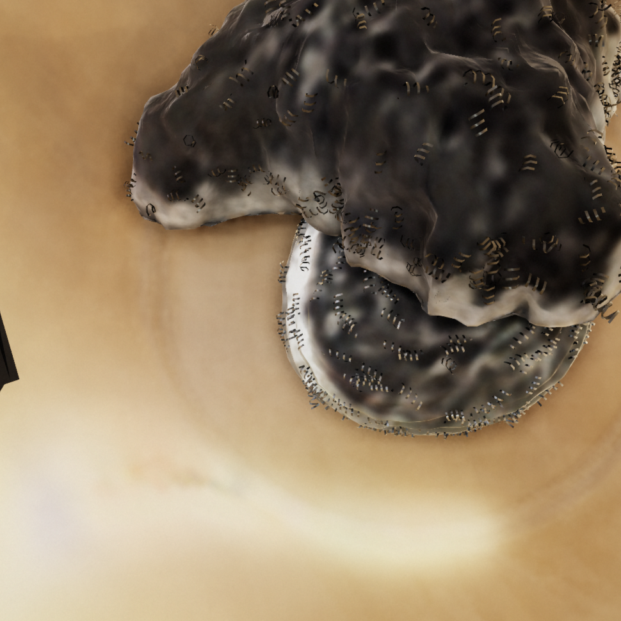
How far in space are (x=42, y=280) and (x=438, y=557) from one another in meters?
0.13

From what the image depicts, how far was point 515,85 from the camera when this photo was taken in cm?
12.1

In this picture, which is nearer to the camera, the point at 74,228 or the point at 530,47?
the point at 530,47

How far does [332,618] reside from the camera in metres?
0.14

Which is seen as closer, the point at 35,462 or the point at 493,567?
the point at 35,462

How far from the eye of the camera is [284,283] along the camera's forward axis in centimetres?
16.8

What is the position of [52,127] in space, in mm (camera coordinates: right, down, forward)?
(-66, -47, 152)

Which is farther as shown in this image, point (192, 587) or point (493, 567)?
point (493, 567)

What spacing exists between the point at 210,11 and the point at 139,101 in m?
0.03

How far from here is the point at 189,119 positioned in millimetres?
149

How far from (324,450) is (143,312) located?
0.230 ft

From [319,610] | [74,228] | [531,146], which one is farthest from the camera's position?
[74,228]

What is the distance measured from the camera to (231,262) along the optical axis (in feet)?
0.63

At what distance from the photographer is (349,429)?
181 millimetres

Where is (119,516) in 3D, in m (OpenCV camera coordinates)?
(-0.044, 0.047, 0.137)

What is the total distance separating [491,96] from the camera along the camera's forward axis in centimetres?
11.8

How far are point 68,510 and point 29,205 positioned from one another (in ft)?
0.24

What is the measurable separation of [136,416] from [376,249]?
8.3 cm

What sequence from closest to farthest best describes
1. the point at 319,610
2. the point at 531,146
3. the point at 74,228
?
1. the point at 531,146
2. the point at 319,610
3. the point at 74,228

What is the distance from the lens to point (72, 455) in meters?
0.14

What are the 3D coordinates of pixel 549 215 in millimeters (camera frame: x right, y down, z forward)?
(46, -18, 115)

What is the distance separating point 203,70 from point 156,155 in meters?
0.03

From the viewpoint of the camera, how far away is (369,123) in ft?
0.41
